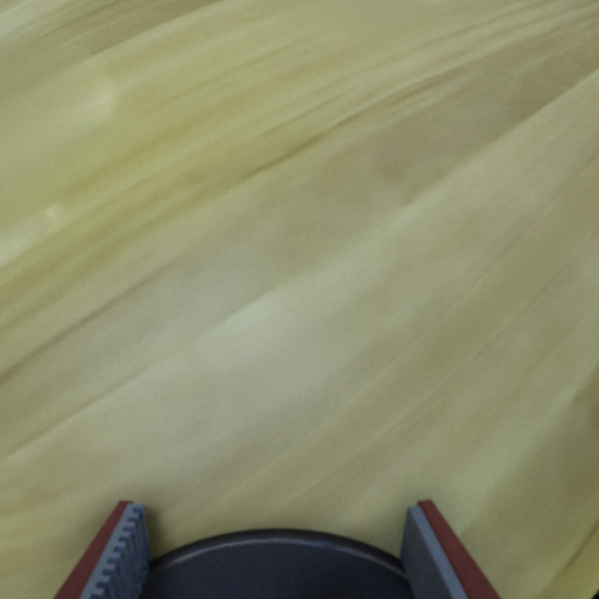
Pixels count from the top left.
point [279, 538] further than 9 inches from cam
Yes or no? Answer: No.
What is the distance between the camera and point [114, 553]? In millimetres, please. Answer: 81 millimetres or so.
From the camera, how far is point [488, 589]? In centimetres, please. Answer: Roughly 7 centimetres.
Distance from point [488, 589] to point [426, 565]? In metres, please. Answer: They're about 0.02 metres apart.
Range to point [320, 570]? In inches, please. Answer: I'd say 4 inches.
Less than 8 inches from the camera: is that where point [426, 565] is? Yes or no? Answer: Yes.
